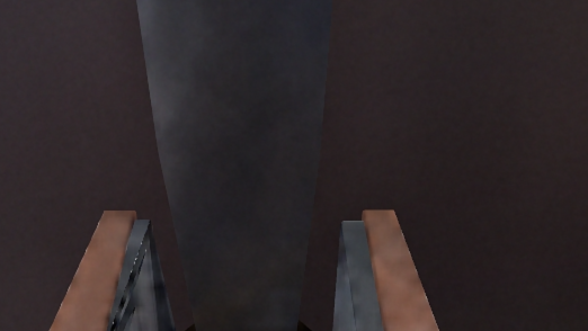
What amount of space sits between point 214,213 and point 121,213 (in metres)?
0.01

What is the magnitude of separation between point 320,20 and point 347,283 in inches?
1.27

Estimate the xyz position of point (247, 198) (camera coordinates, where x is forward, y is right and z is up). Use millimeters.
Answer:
(84, -6, -4)

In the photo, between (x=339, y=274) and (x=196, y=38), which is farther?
(x=339, y=274)

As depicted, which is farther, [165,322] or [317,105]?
[165,322]

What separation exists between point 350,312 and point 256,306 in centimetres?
1.7

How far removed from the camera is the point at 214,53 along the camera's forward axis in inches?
2.91

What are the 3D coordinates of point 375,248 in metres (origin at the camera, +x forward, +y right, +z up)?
(0.086, 0.010, -0.010)

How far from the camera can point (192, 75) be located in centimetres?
7.5

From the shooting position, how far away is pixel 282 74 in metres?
0.07

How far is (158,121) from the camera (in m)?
0.08

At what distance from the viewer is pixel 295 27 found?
0.07 m

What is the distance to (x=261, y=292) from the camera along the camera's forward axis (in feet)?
0.30

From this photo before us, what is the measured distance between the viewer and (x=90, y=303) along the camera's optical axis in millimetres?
77

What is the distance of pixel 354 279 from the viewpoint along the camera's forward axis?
3.24 inches

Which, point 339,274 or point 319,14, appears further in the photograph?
point 339,274

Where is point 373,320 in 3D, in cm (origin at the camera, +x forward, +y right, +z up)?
(7.7, 0.9, -1.7)

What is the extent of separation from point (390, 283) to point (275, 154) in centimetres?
2.0

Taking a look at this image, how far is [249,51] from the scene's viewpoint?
7.4cm

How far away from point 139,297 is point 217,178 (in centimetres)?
1.7
